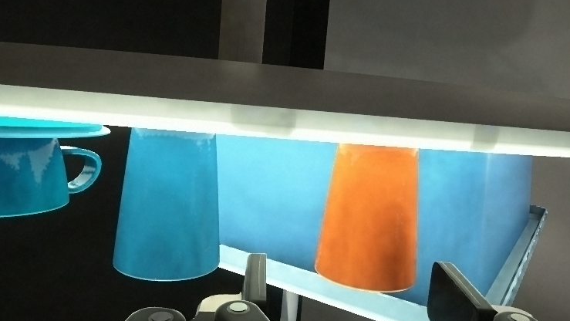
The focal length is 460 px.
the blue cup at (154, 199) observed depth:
15.7 cm.
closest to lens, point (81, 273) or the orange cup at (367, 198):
The orange cup at (367, 198).
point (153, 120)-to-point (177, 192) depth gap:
2.7 cm.
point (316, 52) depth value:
156.4 cm.
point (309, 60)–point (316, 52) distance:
4.7 cm.
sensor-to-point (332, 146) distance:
27.3 cm.
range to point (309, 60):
159.9 cm.
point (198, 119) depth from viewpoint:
13.2 cm.
